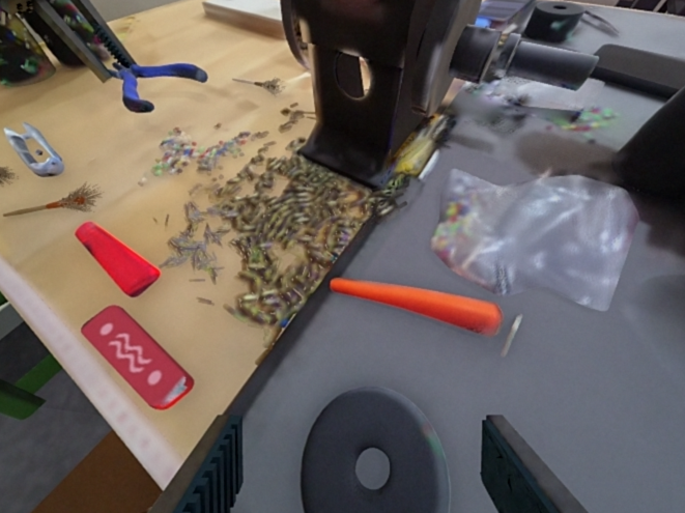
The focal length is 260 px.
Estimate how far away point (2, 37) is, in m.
0.290
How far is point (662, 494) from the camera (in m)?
0.110
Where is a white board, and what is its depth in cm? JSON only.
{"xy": [259, 13], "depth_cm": 41.0}
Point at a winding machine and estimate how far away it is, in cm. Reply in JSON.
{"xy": [399, 13], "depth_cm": 13.8}
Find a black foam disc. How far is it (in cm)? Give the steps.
Pixel: (402, 508)
Edge pixels: (299, 487), (450, 487)
Apparent size = 450 - 299 = 151 px
Physical size ≈ 6.2 cm
Depth = focal length × physical size / apparent size = 260 × 6.2 / 151 = 10.7 cm
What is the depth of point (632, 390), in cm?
13.0
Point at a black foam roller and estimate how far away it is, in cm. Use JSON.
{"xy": [678, 154], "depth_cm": 17.1}
